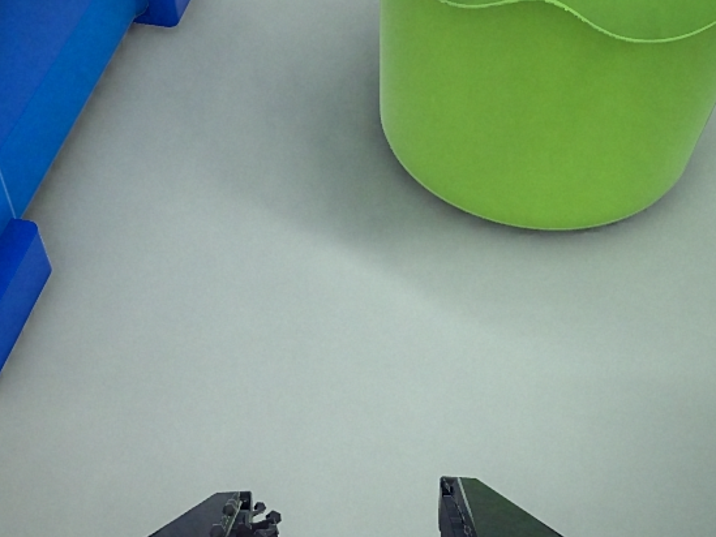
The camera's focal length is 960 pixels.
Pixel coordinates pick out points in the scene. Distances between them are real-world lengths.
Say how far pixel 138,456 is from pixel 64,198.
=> 8.6 cm.
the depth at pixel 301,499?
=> 21.1 cm.
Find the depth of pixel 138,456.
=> 21.6 cm.
